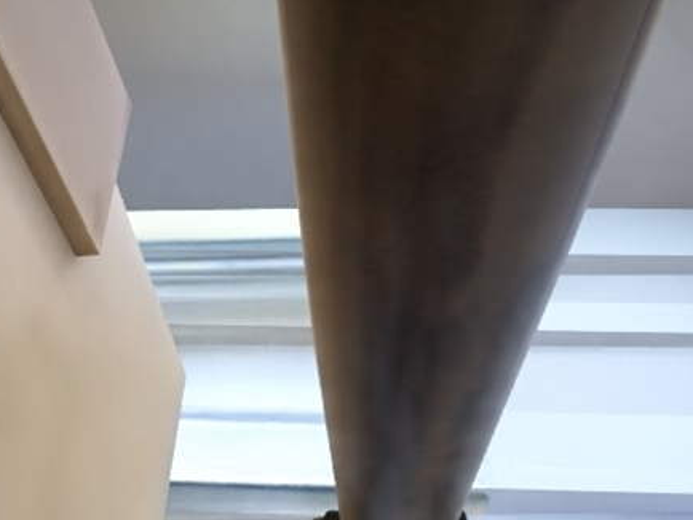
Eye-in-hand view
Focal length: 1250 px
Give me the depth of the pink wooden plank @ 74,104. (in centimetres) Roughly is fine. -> 86 cm
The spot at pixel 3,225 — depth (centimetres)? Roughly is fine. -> 78 cm
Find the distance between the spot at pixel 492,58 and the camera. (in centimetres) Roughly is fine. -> 9 cm
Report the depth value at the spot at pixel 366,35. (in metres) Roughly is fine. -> 0.09 m
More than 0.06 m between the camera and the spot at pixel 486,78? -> yes
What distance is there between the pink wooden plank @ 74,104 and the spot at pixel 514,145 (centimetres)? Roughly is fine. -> 79 cm
